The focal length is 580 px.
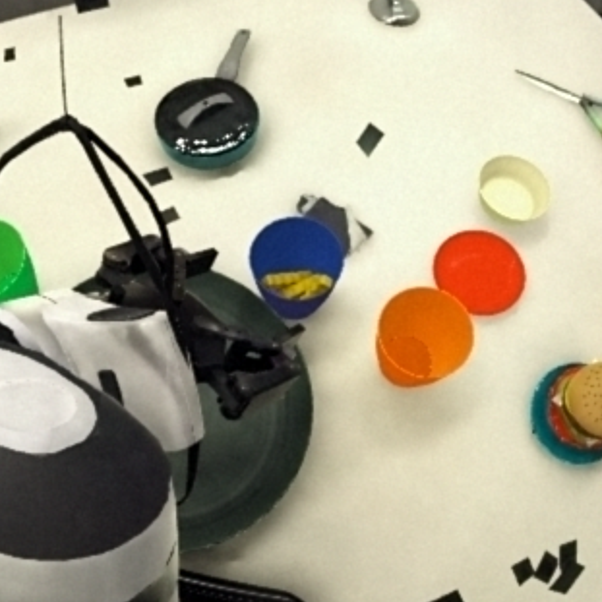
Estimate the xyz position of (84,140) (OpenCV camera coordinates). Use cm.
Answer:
(-9.6, -6.6, 23.8)

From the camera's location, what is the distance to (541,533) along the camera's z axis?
0.464m

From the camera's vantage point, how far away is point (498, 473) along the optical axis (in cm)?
48.7

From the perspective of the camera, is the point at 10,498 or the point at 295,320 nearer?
the point at 10,498

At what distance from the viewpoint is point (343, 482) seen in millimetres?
481

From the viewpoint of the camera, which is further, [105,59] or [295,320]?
[105,59]

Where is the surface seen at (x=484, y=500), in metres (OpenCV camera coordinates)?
(0.152, 0.181, 0.477)

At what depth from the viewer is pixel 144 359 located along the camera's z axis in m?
0.251

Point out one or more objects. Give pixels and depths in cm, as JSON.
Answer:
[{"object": "small red plate", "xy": [496, 285], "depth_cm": 55.4}, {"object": "cookware", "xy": [211, 107], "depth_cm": 58.6}, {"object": "blue cup", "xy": [271, 256], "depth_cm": 52.4}]

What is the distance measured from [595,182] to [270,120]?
1.279 feet

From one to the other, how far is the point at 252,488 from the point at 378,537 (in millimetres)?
109

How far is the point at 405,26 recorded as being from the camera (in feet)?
2.310

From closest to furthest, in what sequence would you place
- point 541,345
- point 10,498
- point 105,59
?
1. point 10,498
2. point 541,345
3. point 105,59

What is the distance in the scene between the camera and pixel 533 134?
64.2 cm

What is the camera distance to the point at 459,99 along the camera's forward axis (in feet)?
2.160

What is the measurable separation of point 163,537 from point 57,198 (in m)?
0.479

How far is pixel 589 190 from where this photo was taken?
61.2cm

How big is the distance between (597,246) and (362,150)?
0.929 feet
